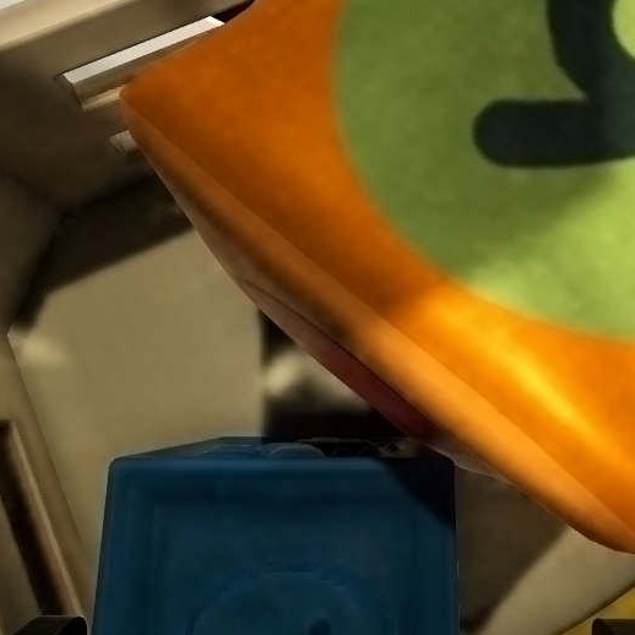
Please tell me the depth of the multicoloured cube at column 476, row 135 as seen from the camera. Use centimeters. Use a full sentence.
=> The distance from the camera to the multicoloured cube at column 476, row 135 is 4.2 cm.
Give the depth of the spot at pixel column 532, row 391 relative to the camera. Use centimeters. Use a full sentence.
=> From the viewpoint of this photo, the spot at pixel column 532, row 391 is 3.5 cm away.
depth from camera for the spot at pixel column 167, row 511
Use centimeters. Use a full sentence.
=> From the look of it, the spot at pixel column 167, row 511 is 6.5 cm from the camera.
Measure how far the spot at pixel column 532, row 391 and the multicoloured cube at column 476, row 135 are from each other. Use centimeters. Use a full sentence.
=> The Euclidean distance from the spot at pixel column 532, row 391 to the multicoloured cube at column 476, row 135 measures 2.7 cm.
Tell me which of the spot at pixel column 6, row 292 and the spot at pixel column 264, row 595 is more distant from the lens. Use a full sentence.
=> Given the spot at pixel column 6, row 292 and the spot at pixel column 264, row 595, the farther one from the lens is the spot at pixel column 6, row 292.
